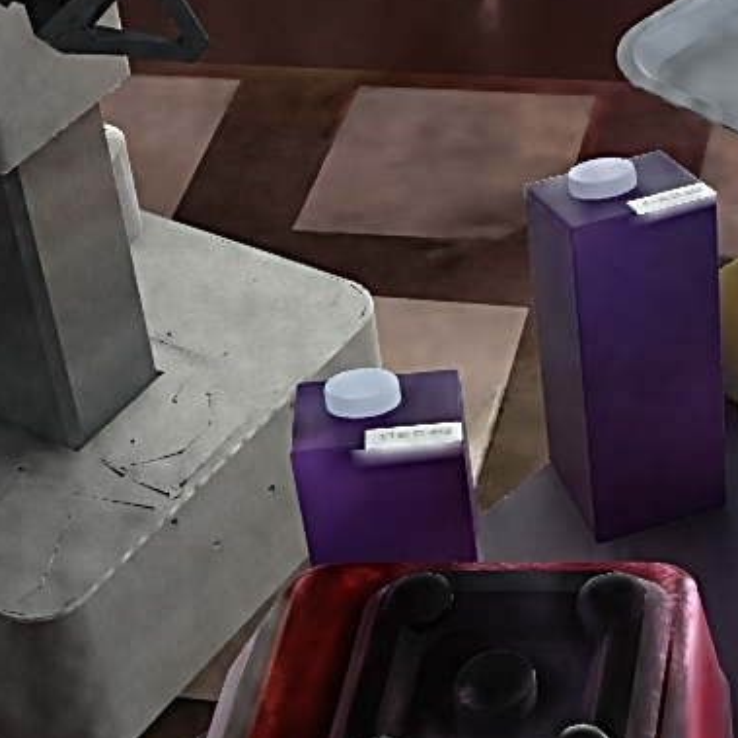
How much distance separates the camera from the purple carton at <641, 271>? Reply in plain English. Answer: The depth is 1.156m.
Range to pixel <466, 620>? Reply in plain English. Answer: The camera is 0.977m from pixel <466, 620>.
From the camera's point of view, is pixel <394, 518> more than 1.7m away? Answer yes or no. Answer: no
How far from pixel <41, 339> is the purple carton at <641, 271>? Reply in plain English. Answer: Straight line: 0.974m.
